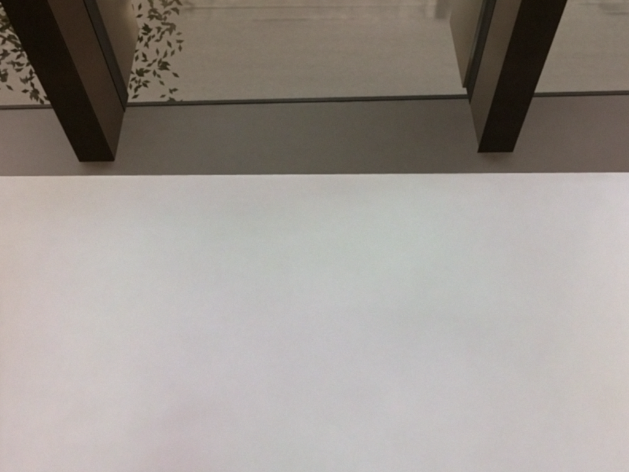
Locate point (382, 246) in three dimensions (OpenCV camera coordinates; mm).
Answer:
(39, 6, 371)

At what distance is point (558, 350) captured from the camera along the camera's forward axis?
334mm

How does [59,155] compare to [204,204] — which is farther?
[59,155]

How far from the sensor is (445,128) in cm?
128.2

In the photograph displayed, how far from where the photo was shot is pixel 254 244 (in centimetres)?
37.3

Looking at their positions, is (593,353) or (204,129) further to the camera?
(204,129)

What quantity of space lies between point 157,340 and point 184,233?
6.7 centimetres

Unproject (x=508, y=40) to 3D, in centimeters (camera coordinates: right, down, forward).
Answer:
(31.1, -31.3, 104.3)

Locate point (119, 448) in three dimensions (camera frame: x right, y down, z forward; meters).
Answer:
(-0.093, 0.101, 0.311)

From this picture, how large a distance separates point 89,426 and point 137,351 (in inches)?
1.67

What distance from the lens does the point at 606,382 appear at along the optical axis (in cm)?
32.4

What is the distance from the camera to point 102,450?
0.310m

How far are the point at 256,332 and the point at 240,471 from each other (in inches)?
2.79

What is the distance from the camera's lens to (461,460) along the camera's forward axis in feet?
1.001

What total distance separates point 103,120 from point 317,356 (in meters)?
0.977

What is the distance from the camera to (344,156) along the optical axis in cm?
124.7

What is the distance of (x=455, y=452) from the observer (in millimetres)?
307

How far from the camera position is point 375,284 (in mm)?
357

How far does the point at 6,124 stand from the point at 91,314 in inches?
43.79

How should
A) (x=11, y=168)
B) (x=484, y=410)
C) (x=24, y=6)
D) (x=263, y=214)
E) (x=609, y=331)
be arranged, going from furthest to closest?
(x=11, y=168) → (x=24, y=6) → (x=263, y=214) → (x=609, y=331) → (x=484, y=410)

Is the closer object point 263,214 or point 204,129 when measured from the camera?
point 263,214

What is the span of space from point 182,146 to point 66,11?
331 millimetres

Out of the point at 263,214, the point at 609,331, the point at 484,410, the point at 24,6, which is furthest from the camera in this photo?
the point at 24,6
